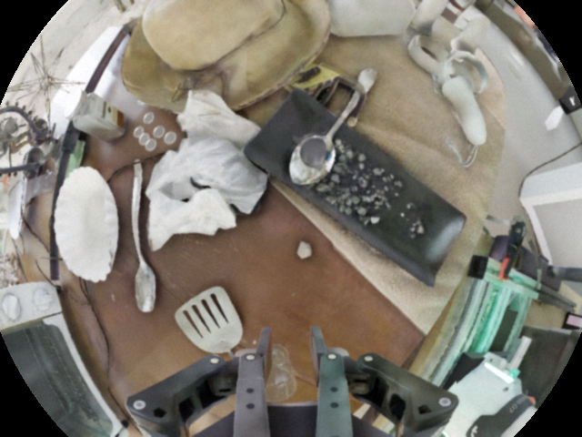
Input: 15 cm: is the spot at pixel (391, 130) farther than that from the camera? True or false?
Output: true
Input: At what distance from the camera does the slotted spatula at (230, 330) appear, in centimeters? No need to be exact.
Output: 23
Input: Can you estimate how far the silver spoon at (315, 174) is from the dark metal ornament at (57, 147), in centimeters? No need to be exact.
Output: 51
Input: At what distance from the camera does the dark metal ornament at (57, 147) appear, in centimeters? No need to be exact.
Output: 23
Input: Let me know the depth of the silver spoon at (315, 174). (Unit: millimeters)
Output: 231
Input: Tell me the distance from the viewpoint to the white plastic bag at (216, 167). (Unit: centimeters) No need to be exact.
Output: 21
